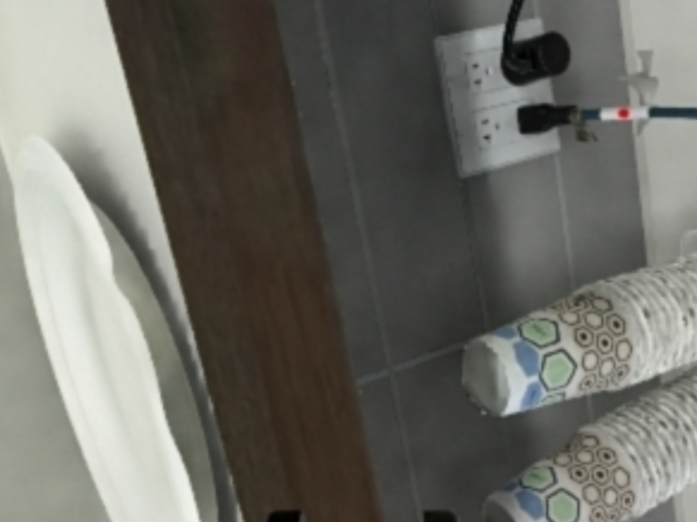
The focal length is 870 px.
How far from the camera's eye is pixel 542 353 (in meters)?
0.631

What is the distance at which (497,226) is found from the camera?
2.524ft

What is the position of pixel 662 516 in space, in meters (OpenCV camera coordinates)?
(0.337, 0.274, 0.900)

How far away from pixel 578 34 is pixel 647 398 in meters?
0.332

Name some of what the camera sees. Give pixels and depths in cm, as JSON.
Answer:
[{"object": "white plate", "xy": [130, 470], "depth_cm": 45.5}]

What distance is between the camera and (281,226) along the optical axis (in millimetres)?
315

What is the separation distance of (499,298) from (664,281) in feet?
0.476

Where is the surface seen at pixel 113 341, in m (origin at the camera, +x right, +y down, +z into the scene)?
(-0.111, 0.039, 0.420)

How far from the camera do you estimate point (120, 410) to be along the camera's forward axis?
0.458 m

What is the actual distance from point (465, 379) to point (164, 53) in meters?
0.438

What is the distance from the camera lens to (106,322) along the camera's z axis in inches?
16.61

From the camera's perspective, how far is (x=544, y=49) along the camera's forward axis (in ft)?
2.322

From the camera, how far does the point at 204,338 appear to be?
0.304 metres

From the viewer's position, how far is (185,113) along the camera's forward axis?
0.973 feet
